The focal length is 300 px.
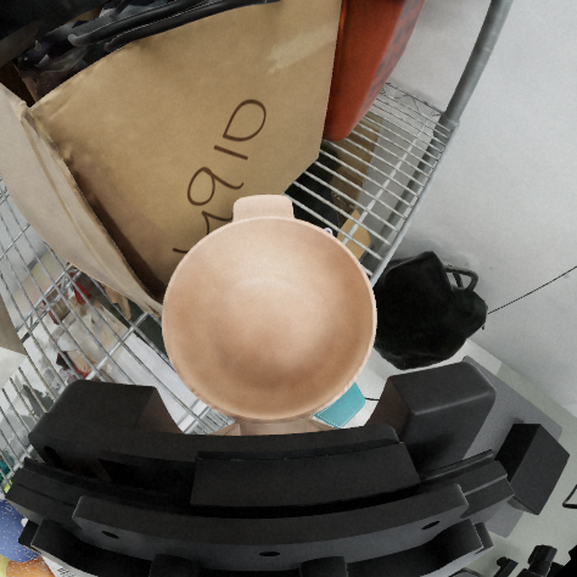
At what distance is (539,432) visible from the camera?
2.420ft

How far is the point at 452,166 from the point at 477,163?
0.189ft

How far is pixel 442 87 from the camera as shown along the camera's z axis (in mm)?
386

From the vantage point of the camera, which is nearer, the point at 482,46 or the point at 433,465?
the point at 433,465

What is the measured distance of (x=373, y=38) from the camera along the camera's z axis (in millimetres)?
188

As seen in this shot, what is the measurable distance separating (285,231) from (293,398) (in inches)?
4.15

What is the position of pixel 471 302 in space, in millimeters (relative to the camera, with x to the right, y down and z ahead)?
(441, 44, 634)

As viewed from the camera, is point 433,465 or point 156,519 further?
point 433,465

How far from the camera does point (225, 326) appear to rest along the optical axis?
0.206 m

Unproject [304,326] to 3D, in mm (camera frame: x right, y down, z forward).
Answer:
(12, 27, 208)

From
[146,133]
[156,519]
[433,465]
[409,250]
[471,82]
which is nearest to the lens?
[156,519]

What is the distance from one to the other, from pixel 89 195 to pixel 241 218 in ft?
0.304

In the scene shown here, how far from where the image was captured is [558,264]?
505 millimetres

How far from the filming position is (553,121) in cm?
29.8

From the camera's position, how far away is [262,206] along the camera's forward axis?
18.5 centimetres

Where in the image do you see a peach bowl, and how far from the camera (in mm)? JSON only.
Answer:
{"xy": [269, 313], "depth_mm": 211}

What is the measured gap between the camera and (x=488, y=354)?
0.999 metres

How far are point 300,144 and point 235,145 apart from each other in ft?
0.331
